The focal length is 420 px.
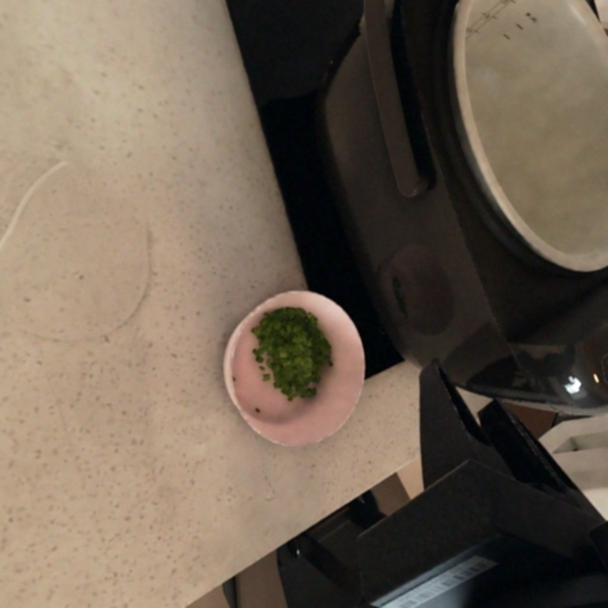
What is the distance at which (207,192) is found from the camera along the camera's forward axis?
348mm

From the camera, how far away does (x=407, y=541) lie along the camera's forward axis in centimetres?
11.0

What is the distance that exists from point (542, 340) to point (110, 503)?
0.305 meters

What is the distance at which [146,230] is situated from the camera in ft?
1.052

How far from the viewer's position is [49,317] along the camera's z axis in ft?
0.934

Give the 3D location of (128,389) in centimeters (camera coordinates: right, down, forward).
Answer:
(-12.7, 6.2, 30.5)

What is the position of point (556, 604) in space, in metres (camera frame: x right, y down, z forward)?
(0.060, 0.071, 0.100)

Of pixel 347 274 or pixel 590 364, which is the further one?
pixel 347 274

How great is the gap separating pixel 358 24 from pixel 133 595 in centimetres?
43.6

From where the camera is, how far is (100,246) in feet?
0.997

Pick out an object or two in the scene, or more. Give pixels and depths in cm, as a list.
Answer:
- green chopped scallions (300, 359): 35.9 cm
- pink bowl (312, 427): 34.3 cm

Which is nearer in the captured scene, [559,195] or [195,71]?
[195,71]

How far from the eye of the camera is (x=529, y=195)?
1.410 ft

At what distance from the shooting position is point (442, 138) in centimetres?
25.8

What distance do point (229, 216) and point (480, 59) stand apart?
0.279 meters

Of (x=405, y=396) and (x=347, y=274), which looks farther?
(x=405, y=396)

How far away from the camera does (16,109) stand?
0.935 feet

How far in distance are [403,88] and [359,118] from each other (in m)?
0.047
